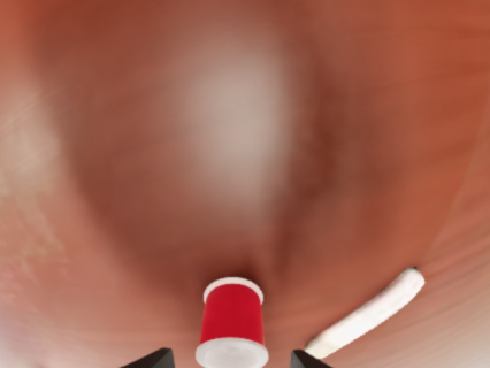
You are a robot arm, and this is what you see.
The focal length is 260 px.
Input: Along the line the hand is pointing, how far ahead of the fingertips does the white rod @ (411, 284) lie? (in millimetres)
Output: ~23 millimetres
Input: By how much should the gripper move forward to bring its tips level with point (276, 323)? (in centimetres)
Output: ~3.7 centimetres
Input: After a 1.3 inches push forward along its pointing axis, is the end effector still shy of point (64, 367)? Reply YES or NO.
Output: YES
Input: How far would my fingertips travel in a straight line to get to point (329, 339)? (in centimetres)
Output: ~5.8 centimetres
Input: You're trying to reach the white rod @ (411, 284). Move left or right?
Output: right
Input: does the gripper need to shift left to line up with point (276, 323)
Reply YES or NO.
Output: NO
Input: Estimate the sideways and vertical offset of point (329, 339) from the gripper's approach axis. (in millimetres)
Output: 43 millimetres to the right; 17 millimetres down
